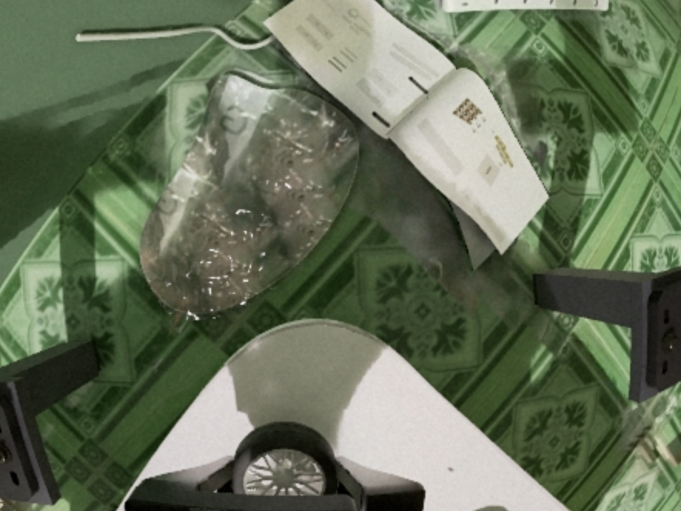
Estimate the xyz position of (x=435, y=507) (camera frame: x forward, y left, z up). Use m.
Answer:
(0.218, -0.062, -0.154)

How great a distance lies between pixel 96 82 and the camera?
0.33 m

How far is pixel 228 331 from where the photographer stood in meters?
0.46

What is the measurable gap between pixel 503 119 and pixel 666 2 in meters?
0.61

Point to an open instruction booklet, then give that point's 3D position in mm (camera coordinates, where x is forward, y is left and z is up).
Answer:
(336, 20), at (447, -1, 284)

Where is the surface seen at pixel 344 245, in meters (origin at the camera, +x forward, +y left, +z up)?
(0.471, -0.004, 0.011)

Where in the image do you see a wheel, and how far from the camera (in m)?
(327,480), 0.166 m

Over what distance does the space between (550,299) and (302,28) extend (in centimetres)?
44.0

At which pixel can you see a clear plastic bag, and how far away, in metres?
[210,150], 0.420 metres

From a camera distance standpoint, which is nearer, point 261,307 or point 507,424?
point 261,307

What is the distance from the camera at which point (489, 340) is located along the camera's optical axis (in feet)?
1.62

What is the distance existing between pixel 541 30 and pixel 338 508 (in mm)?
645

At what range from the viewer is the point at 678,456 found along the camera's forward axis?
559 millimetres

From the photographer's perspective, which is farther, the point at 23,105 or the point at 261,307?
the point at 261,307

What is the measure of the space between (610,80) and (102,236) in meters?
0.76

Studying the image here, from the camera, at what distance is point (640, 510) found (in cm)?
55.0

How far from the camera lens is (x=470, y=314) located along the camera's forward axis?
19.34 inches

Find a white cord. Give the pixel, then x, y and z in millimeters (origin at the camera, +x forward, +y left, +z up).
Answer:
(236, 43), at (433, 118, 251)

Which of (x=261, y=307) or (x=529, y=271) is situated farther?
(x=529, y=271)

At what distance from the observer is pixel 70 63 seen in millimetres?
276

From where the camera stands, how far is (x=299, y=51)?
17.47 inches
